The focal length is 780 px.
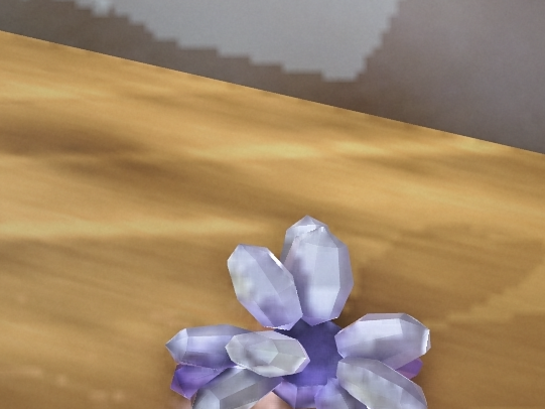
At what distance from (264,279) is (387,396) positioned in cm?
5.1

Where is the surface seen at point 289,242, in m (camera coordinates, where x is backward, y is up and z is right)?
(-0.260, -0.013, 0.006)

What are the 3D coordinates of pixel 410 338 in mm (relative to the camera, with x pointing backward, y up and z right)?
(-225, -39, 40)

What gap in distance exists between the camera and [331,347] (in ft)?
0.812

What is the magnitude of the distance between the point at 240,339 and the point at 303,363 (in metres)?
0.022

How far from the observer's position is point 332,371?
0.242 m

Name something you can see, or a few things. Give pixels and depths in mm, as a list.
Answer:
- purple ornament (350, 361): 232 mm

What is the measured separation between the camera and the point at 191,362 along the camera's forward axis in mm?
234

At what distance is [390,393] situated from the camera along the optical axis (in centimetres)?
21.9

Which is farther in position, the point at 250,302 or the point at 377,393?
the point at 250,302

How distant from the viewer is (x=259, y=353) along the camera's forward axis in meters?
0.215

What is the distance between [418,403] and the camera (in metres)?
0.218

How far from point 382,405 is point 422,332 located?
0.079 feet

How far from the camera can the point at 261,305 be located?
242mm

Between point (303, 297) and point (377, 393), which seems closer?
point (377, 393)

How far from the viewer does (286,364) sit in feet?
0.724

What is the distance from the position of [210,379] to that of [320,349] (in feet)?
0.120
